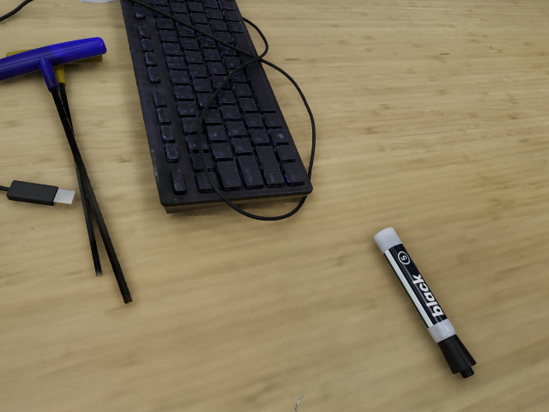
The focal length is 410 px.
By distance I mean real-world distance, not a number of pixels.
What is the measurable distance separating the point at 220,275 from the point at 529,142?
15.75 inches

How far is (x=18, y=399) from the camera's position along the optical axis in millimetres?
235

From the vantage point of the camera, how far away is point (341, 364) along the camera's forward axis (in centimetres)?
28.9

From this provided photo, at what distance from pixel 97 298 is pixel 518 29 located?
2.260ft

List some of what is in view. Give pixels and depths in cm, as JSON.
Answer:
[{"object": "black marker", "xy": [428, 306], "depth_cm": 31.0}, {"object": "black cable", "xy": [244, 213], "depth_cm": 30.3}]

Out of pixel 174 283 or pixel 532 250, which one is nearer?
pixel 174 283

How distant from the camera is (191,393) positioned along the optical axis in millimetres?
257

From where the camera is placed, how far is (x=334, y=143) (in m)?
0.404

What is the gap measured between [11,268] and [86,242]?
4.8 centimetres

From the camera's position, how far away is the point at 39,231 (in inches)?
11.44

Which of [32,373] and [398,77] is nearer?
[32,373]

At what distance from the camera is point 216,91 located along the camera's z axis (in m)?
0.366

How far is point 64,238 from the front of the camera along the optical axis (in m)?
0.292

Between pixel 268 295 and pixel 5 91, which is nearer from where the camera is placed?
pixel 268 295

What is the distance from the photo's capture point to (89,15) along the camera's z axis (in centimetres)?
42.4

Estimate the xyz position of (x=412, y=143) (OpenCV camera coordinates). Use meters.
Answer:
(0.144, -0.065, 0.431)

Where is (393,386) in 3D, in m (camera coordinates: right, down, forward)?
(0.083, 0.127, 0.288)

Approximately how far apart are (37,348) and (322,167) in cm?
26.2
